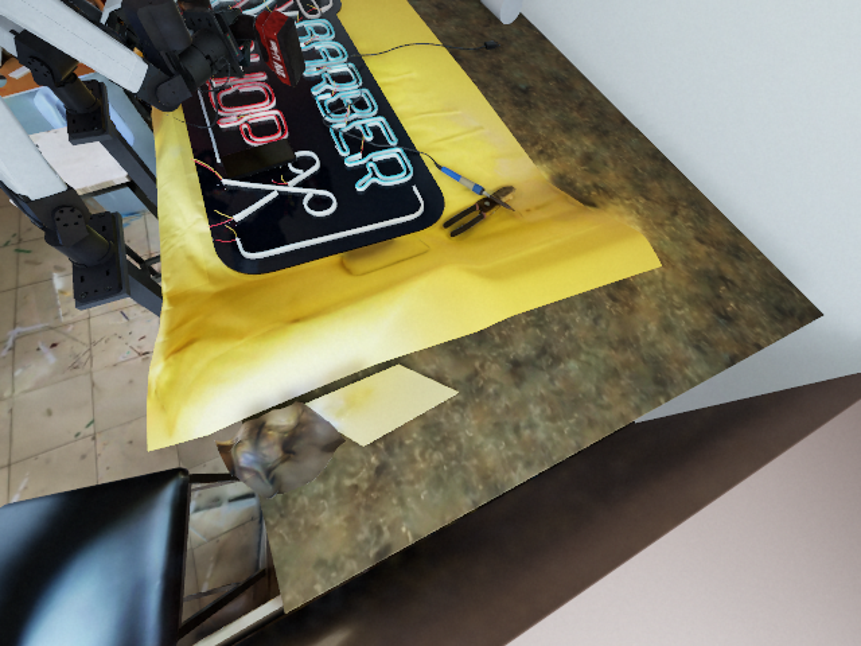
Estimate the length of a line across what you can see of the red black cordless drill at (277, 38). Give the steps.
True span ≈ 9.4 cm
Edge pixels: (262, 55), (294, 20)
Span in pixels = sqrt((294 - 262)^2 + (55 - 20)^2) = 47 px
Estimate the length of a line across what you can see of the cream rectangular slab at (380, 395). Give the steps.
True span ≈ 10.1 cm
Edge pixels: (372, 375), (394, 429)
Span in pixels = sqrt((394 - 372)^2 + (429 - 375)^2) = 58 px
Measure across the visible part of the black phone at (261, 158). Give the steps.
True span ≈ 16.0 cm
Edge pixels: (224, 169), (293, 149)
Span in pixels = sqrt((293 - 224)^2 + (169 - 149)^2) = 72 px
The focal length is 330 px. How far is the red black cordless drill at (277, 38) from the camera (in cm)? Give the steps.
Distance = focal length * true span / span in pixels = 330 * 9.4 / 47 = 66.0 cm
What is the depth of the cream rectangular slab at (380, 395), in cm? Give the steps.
Distance = focal length * true span / span in pixels = 330 * 10.1 / 58 = 57.5 cm
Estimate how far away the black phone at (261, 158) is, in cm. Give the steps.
Distance = focal length * true span / span in pixels = 330 * 16.0 / 72 = 73.3 cm
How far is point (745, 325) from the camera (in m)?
0.720
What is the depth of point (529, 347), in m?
0.649
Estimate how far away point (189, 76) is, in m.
0.582
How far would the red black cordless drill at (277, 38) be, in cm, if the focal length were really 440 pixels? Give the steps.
Distance = focal length * true span / span in pixels = 440 * 9.4 / 47 = 88.0 cm
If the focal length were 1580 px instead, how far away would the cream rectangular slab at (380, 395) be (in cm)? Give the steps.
Distance = focal length * true span / span in pixels = 1580 * 10.1 / 58 = 275.1 cm
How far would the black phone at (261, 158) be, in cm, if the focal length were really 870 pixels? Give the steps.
Distance = focal length * true span / span in pixels = 870 * 16.0 / 72 = 193.3 cm
